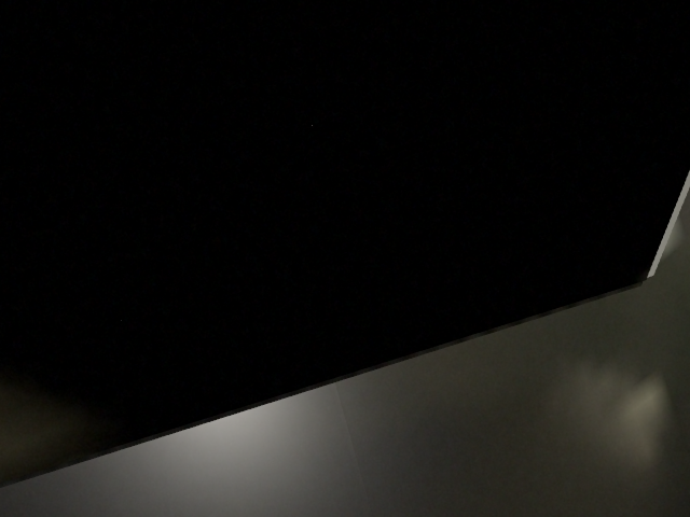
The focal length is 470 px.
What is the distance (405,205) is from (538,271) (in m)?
0.748

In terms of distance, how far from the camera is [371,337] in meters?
1.888

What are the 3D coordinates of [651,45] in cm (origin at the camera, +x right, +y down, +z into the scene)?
(88.8, -61.6, 132.5)

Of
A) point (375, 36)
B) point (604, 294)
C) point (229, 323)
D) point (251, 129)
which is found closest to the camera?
point (375, 36)

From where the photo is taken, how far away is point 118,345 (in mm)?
1583

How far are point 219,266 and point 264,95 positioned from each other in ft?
1.865

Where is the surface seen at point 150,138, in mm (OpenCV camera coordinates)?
(-464, -287, 1150)

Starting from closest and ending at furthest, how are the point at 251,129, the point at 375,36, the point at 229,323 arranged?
the point at 375,36
the point at 251,129
the point at 229,323

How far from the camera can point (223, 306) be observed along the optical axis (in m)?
1.590

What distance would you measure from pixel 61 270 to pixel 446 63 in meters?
1.185

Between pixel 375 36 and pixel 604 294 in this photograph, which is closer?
pixel 375 36

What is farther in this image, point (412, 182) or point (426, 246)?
point (426, 246)

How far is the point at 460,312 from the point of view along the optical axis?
6.342 ft

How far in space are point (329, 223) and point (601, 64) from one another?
0.917 meters

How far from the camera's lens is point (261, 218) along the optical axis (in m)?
1.393

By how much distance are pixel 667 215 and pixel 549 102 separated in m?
0.925

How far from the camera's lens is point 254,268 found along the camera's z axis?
59.93 inches

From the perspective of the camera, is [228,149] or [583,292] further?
[583,292]

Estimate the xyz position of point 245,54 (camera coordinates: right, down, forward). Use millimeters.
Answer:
(-225, -463, 1080)

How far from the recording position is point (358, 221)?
58.96 inches

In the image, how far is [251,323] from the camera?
65.84 inches

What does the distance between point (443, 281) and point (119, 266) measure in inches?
43.39

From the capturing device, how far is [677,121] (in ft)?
5.106
